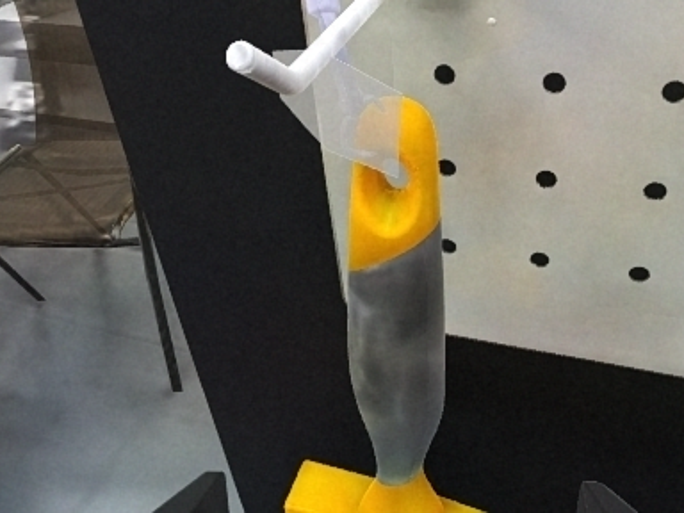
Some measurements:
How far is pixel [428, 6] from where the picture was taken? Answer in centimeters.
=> 18.2 cm
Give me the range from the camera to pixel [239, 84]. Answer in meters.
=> 0.262 m
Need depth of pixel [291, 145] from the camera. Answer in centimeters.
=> 27.2 cm
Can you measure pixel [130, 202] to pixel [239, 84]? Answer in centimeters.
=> 125.6 cm
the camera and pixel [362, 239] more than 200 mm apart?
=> no
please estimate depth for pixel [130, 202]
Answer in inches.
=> 57.4 in
